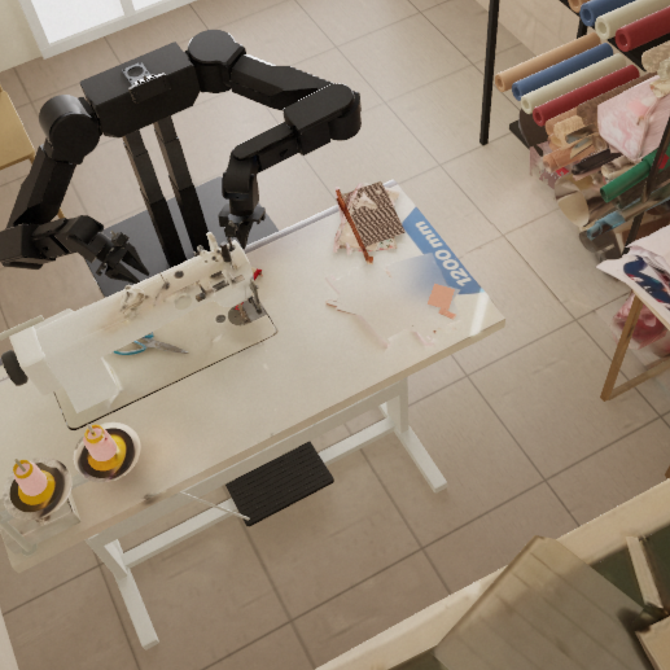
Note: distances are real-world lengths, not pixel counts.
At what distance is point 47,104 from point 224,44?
455 millimetres

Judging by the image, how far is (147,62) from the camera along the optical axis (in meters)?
2.16

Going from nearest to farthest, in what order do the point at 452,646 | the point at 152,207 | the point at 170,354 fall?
the point at 452,646, the point at 170,354, the point at 152,207

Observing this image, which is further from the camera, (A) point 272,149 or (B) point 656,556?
(A) point 272,149

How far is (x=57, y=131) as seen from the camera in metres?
2.07

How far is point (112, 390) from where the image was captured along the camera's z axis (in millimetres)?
1993

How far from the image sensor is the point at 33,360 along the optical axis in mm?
1799

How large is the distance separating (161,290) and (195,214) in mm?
845

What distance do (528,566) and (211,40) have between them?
1.45m

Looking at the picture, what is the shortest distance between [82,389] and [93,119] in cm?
65.8

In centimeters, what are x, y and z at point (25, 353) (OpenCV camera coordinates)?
(-64.0, 3.7, 181.2)

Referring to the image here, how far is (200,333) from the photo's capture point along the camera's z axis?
2.08 m

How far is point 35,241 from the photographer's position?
2.16 m

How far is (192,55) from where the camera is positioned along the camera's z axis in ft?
7.10

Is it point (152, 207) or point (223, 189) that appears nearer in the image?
point (223, 189)

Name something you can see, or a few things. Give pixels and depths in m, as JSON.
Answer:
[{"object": "brown patterned fabric", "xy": [375, 222], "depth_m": 2.221}, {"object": "white sewing machine", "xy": [171, 305], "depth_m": 1.890}, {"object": "thread stand", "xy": [60, 494], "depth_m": 1.663}, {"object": "pink thread cone", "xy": [99, 456], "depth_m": 1.656}]

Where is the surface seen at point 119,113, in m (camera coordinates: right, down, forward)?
(-0.521, -0.537, 2.127)

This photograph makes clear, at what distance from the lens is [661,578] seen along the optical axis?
1539 mm
